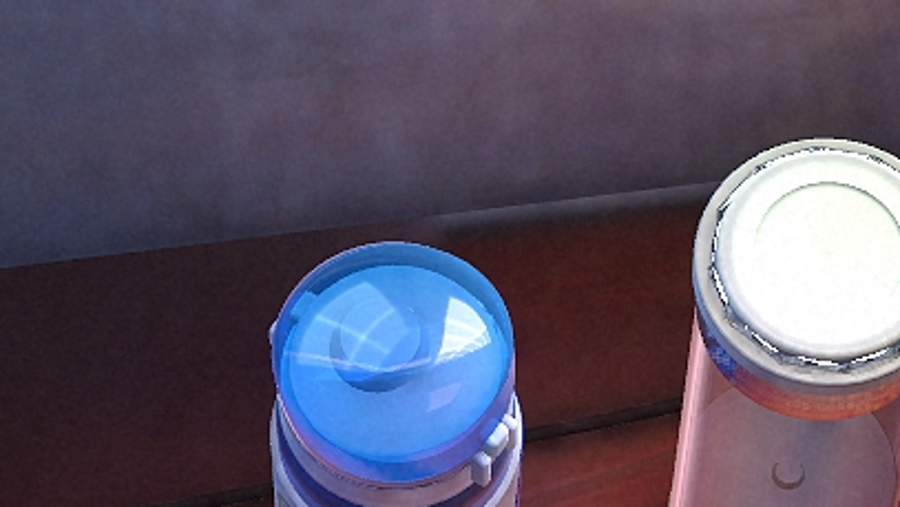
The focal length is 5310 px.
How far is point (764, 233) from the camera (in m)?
1.424
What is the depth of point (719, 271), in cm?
142.1
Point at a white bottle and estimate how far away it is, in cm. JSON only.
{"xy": [396, 415], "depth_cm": 142.4}
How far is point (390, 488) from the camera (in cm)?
145.3
